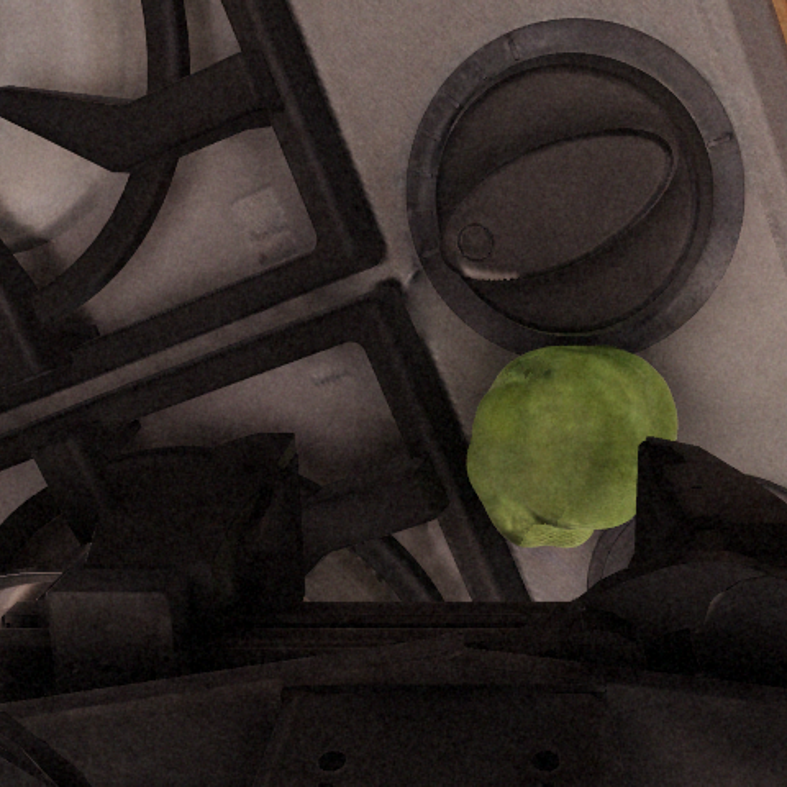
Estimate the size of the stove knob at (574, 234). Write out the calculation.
Physical span ≈ 4.6 cm
Opposite edges: (574, 52), (574, 336)
Span in the image = 336 − 52 = 284 px
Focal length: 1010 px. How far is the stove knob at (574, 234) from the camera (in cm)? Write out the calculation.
Distance = focal length × physical span / span in the image = 1010 × 4.6 / 284 = 16.4 cm
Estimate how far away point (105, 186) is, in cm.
19.2
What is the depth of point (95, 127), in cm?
17.0
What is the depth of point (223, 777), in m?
0.087
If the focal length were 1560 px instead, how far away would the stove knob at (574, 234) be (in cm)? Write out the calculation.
Distance = focal length × physical span / span in the image = 1560 × 4.6 / 284 = 25.3 cm
